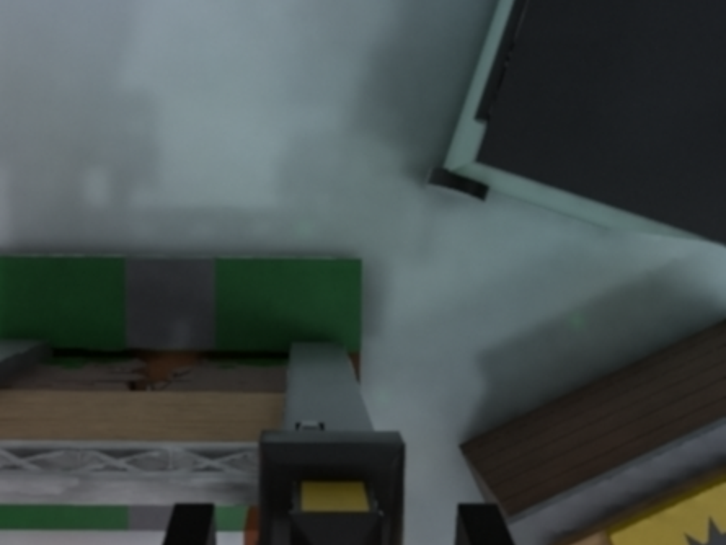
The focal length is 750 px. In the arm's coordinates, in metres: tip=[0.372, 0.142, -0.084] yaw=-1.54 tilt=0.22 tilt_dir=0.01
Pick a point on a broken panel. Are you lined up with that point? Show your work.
Broken panel: pixel (103, 381)
Where the gripper would land: (334, 524)
Error right in the image ~ -0.092 m
Error up in the image ~ 0.006 m
Image right, in the arm's axes = (cos(yaw), sin(yaw)) = (cos(-1.54), sin(-1.54)) = (0.031, -1.000)
Image up, in the arm's axes = (-sin(yaw), cos(yaw)) = (1.000, 0.031)
Move = error right * image right + error up * image up = -0.092 * (0.031, -1.000) + 0.006 * (1.000, 0.031) = (0.003, 0.092) m
New position = tip + move = (0.372, 0.142) + (0.003, 0.092) = (0.375, 0.234) m
Distance to move = sqrt(0.003**2 + 0.092**2) = 0.092 m
Lined up (within 0.02 m)? 0.092 >= 0.02, so no
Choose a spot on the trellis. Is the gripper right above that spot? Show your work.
Trellis: pixel (17, 483)
Where the gripper would land: (334, 524)
Error right in the image ~ -0.081 m
Error up in the image ~ 0.004 m
Image right, in the arm's axes = (cos(yaw), sin(yaw)) = (cos(-1.54), sin(-1.54)) = (0.031, -1.000)
Image up, in the arm's axes = (-sin(yaw), cos(yaw)) = (1.000, 0.031)
Move = error right * image right + error up * image up = -0.081 * (0.031, -1.000) + 0.004 * (1.000, 0.031) = (0.001, 0.081) m
New position = tip + move = (0.372, 0.142) + (0.001, 0.081) = (0.373, 0.223) m
Distance to move = sqrt(0.001**2 + 0.081**2) = 0.081 m
Lined up (within 0.02 m)? 0.081 >= 0.02, so no
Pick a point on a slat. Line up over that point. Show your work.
Slat: pixel (17, 415)
Where the gripper would land: (334, 524)
Error right in the image ~ -0.106 m
Error up in the image ~ 0.005 m
Image right, in the arm's axes = (cos(yaw), sin(yaw)) = (cos(-1.54), sin(-1.54)) = (0.031, -1.000)
Image up, in the arm's axes = (-sin(yaw), cos(yaw)) = (1.000, 0.031)
Move = error right * image right + error up * image up = -0.106 * (0.031, -1.000) + 0.005 * (1.000, 0.031) = (0.002, 0.106) m
New position = tip + move = (0.372, 0.142) + (0.002, 0.106) = (0.374, 0.248) m
Distance to move = sqrt(0.002**2 + 0.106**2) = 0.106 m
Lined up before moving (within 0.02 m)? 0.106 >= 0.02, so no
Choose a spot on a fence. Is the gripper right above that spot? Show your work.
Fence: pixel (101, 322)
Where the gripper would land: (334, 524)
Error right in the image ~ -0.107 m
Error up in the image ~ 0.024 m
Image right, in the arm's axes = (cos(yaw), sin(yaw)) = (cos(-1.54), sin(-1.54)) = (0.031, -1.000)
Image up, in the arm's axes = (-sin(yaw), cos(yaw)) = (1.000, 0.031)
Move = error right * image right + error up * image up = -0.107 * (0.031, -1.000) + 0.024 * (1.000, 0.031) = (0.021, 0.108) m
New position = tip + move = (0.372, 0.142) + (0.021, 0.108) = (0.393, 0.250) m
Distance to move = sqrt(0.021**2 + 0.108**2) = 0.110 m
Lined up (within 0.02 m)? 0.110 >= 0.02, so no
